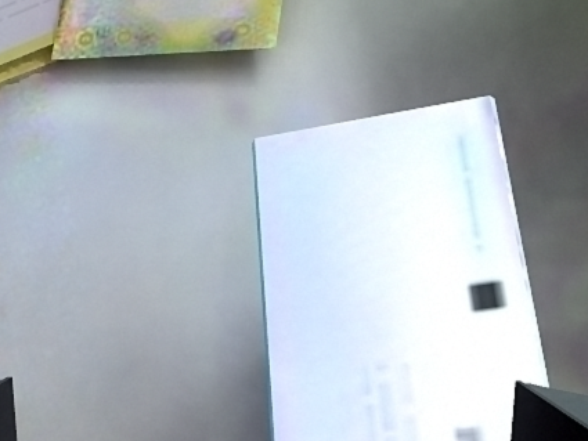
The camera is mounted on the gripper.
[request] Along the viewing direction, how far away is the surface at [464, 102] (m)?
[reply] 0.174
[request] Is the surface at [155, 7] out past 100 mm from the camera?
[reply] yep
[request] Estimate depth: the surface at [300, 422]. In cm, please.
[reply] 15.7
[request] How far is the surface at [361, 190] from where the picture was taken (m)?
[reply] 0.171
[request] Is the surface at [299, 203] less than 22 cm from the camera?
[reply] yep
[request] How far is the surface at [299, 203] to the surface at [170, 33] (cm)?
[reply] 14.2
